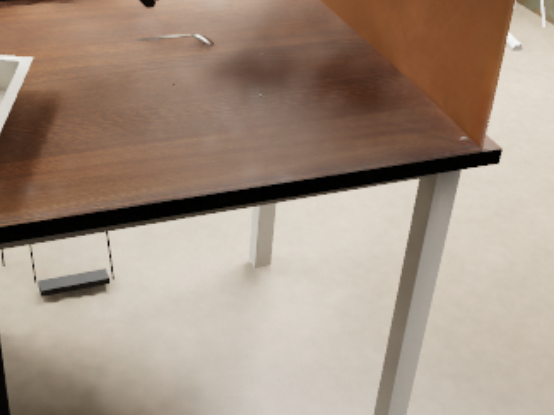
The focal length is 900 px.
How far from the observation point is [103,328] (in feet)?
6.680

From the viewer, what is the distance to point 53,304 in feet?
6.855

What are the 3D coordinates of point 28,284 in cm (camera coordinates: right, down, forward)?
(-60.3, 18.7, 214.3)

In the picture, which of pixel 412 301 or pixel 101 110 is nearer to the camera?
pixel 101 110

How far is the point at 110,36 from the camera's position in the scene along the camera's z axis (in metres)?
1.590

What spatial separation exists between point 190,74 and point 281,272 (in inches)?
34.52

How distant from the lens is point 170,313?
82.61 inches

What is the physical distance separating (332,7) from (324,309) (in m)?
0.750

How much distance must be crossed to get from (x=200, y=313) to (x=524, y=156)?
1256 mm

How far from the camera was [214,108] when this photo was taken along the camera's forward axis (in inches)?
54.88

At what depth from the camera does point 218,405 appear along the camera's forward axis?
187.3cm

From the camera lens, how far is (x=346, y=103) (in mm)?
1439

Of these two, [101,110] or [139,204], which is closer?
[139,204]

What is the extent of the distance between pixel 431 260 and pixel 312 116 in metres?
0.321

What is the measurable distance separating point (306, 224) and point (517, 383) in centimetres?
70.8

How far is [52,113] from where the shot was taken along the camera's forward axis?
1.344m

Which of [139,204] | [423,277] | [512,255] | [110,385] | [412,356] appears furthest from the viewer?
[512,255]

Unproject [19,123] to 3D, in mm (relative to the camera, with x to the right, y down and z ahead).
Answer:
(-383, -125, 1312)

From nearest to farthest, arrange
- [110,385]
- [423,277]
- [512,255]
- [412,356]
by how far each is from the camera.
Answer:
[423,277]
[412,356]
[110,385]
[512,255]

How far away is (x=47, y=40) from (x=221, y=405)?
2.720ft

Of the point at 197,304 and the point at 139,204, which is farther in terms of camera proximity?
the point at 197,304

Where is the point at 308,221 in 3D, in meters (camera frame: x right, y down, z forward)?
(0.085, 0.037, 2.454)

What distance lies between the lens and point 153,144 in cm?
129.1
